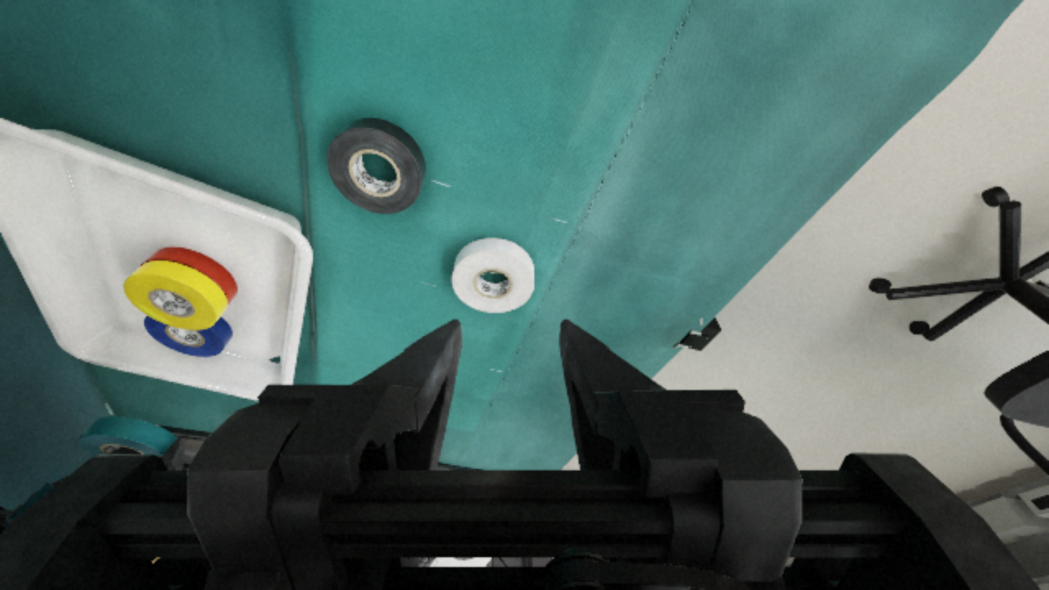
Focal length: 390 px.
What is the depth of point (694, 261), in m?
0.388
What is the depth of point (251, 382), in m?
0.474
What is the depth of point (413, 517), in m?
0.063
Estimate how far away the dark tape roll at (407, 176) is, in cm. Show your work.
Real span ~ 6.9 cm
Edges: (346, 198), (409, 135)
Span in pixels = sqrt((409 - 346)**2 + (198 - 135)**2) = 89 px
Distance = focal length * real span / span in pixels = 390 * 6.9 / 89 = 30.2 cm
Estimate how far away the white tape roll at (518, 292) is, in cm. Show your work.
Real span ~ 7.4 cm
Edges: (452, 275), (533, 275)
Span in pixels = 533 - 452 = 81 px
Distance = focal length * real span / span in pixels = 390 * 7.4 / 81 = 35.6 cm
